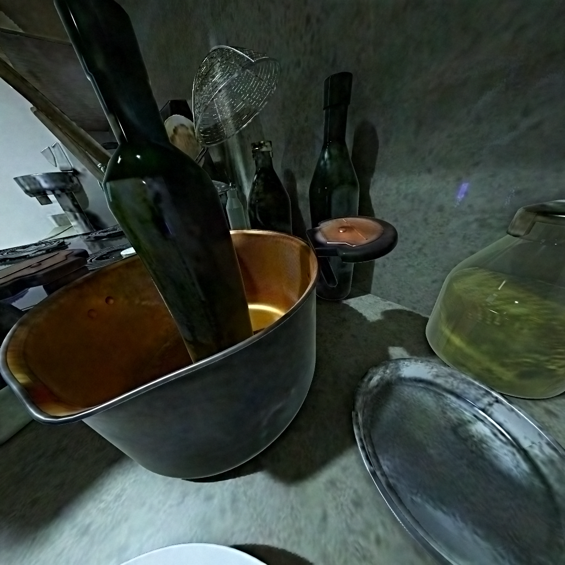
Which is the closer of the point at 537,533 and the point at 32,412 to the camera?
the point at 32,412

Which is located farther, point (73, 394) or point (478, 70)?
point (478, 70)

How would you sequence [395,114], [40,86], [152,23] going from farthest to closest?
[40,86]
[152,23]
[395,114]

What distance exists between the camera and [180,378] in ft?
0.271

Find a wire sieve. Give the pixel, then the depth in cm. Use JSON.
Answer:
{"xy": [249, 65], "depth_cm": 18.0}

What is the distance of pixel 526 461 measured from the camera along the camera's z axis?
0.441 ft

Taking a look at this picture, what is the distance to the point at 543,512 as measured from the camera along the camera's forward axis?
0.116 meters

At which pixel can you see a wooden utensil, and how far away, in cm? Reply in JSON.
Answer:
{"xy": [102, 155], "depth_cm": 22.8}

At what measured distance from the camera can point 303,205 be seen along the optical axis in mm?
349

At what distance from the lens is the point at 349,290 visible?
12.51 inches

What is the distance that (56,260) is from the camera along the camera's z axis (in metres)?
0.170

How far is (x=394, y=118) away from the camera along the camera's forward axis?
8.14 inches

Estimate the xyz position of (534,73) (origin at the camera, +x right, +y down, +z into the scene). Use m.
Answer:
(0.190, -0.158, 0.139)

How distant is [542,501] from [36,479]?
0.377 meters

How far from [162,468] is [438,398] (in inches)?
9.26

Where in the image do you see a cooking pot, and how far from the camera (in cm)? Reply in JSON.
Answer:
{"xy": [88, 361], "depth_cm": 16.2}

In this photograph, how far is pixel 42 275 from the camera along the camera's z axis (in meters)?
0.147

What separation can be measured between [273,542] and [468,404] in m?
0.190

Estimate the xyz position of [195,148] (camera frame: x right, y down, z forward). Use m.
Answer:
(-0.141, -0.218, 0.300)

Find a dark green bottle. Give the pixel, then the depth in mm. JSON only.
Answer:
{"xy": [176, 229], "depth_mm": 118}

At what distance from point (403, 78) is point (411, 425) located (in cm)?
33.4
